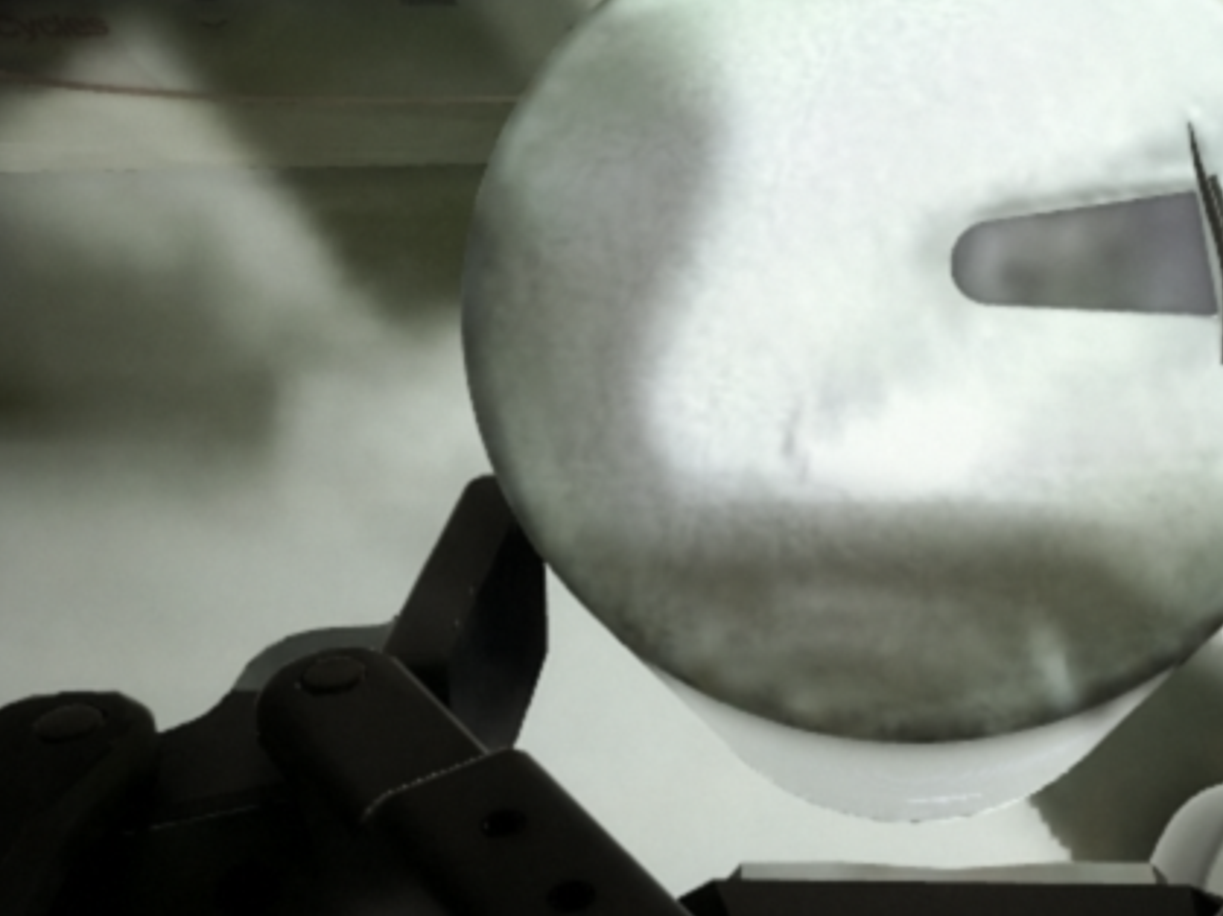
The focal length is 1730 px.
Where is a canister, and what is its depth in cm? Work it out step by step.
Position in the image: (798, 272)
Endpoints: (601, 624), (1222, 3)
Size in the image = sqrt((1222 - 601)**2 + (624 - 3)**2) = 878 px
Actual size ~ 8.4 cm
Depth = focal length * actual size / size in the image = 1730 * 8.4 / 878 = 16.6 cm
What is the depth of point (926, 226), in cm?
16.3
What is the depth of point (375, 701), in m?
0.134
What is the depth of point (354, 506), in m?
0.486
